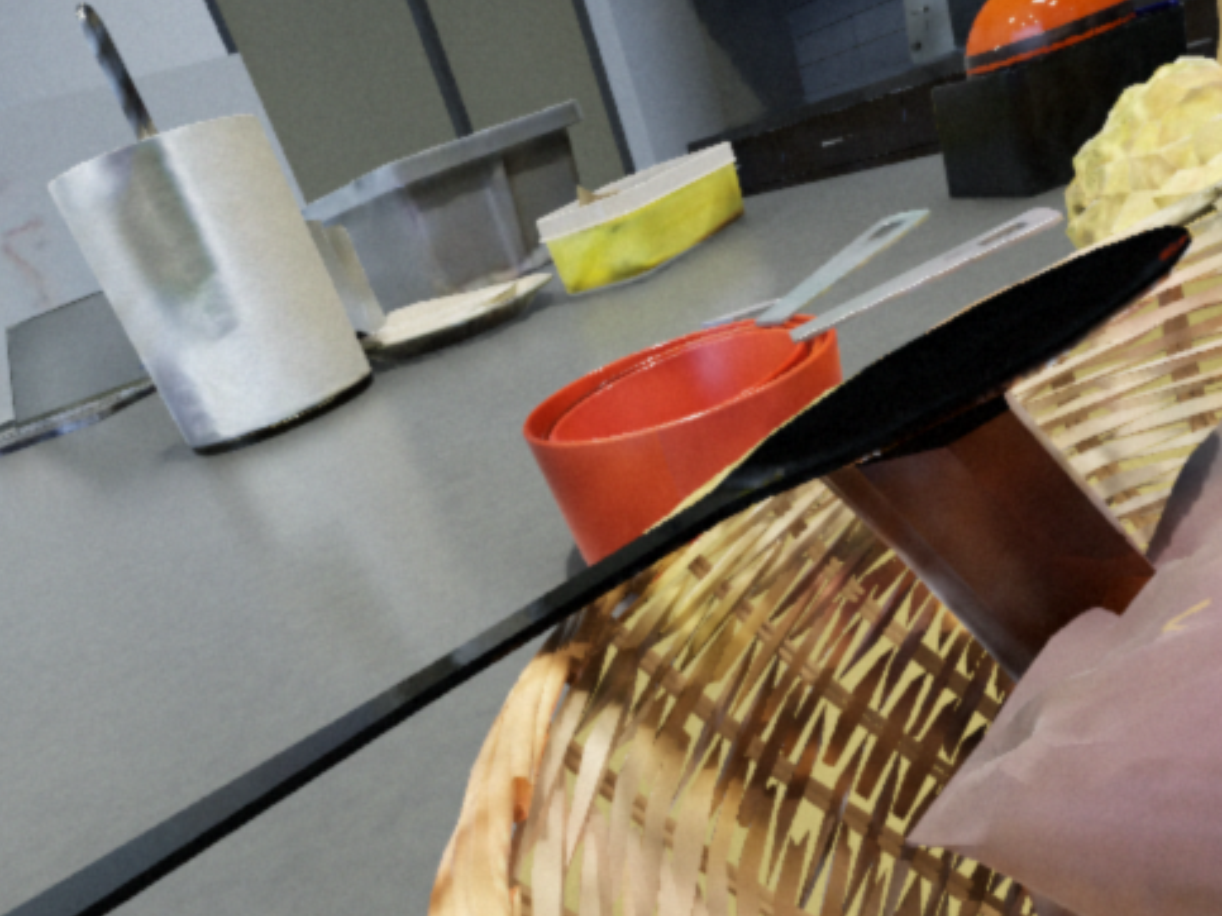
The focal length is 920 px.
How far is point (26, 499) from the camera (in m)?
0.858
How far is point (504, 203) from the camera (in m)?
1.089
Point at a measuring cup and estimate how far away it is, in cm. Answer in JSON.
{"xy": [914, 218], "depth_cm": 29.8}
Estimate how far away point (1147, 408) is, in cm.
17.1
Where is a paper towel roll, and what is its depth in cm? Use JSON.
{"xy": [218, 297], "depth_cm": 65.3}
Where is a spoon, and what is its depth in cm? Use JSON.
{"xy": [823, 441], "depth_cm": 11.8}
